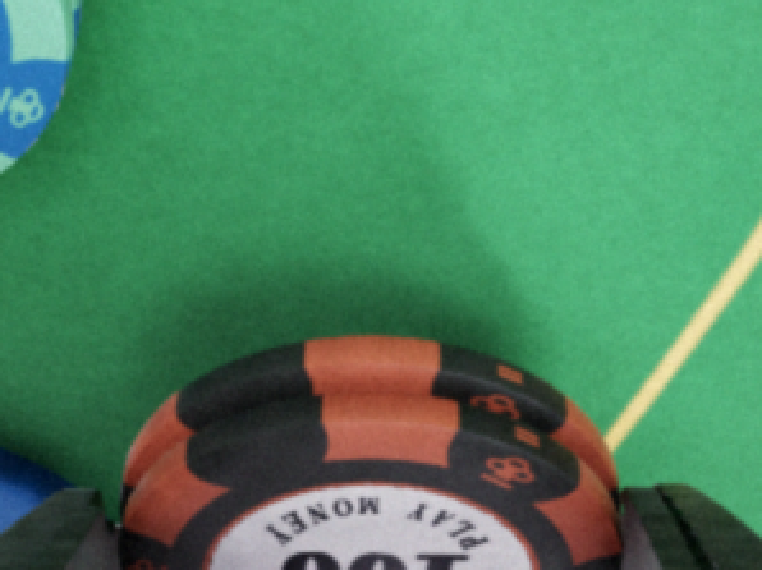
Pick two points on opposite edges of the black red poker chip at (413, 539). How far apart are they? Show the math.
True span ≈ 3.8 cm
Edges: (117, 539), (623, 539)
Span in pixels = 623 - 117 = 506 px
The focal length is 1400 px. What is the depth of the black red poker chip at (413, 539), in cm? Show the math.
Distance from the camera = focal length · true span / span in pixels = 1400 · 3.8 / 506 = 10.5 cm
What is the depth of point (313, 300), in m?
0.129
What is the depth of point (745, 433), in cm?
14.3
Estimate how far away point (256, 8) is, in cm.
10.6
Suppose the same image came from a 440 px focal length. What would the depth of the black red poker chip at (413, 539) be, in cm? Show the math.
Distance from the camera = focal length · true span / span in pixels = 440 · 3.8 / 506 = 3.3 cm
